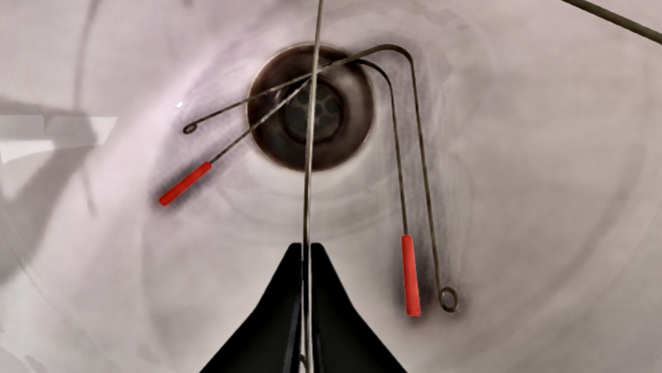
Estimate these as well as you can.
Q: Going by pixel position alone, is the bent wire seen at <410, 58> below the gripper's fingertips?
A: No.
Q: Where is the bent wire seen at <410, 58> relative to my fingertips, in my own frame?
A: Right 5.4 cm, up 2.9 cm, forward 11.4 cm.
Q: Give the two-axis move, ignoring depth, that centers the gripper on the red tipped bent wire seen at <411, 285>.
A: Right 4.4 cm, down 4.2 cm.
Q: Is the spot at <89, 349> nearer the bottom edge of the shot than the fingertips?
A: Yes.
